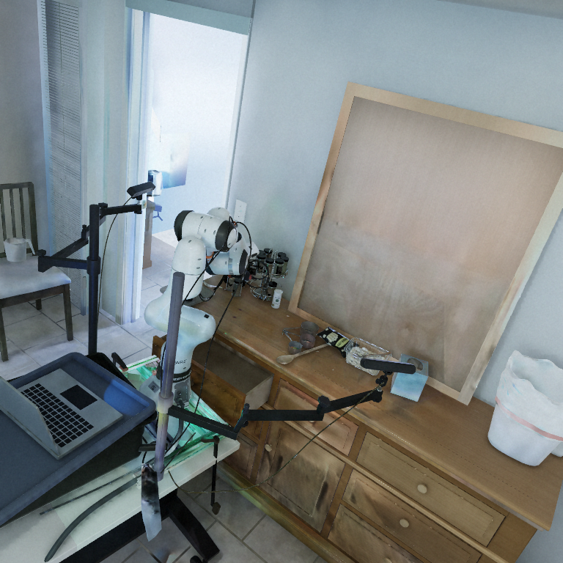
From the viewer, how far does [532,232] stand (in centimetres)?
165.4

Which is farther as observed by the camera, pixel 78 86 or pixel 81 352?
pixel 81 352

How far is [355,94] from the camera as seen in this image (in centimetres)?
191.2

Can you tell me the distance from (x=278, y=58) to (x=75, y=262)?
1.27m

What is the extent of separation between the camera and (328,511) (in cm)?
208.1

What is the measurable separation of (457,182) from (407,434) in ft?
3.13

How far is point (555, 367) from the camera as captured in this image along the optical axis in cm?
170.4

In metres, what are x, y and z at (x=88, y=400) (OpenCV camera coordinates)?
(-0.596, 0.368, 1.441)

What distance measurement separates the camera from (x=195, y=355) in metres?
2.29

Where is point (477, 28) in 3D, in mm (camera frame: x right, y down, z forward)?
(679, -874, 1616)

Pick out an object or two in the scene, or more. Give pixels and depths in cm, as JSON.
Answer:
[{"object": "laptop", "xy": [69, 426], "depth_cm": 134.1}, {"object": "chair", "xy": [17, 281], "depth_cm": 279.4}, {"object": "white container", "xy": [534, 425], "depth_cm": 159.5}]

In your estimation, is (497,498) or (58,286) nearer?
(497,498)

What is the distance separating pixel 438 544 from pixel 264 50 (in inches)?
86.08

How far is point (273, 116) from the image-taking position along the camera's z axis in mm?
2194

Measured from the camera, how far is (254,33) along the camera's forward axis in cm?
212.4

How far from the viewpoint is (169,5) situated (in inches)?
90.88

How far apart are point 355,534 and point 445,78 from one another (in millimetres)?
1883
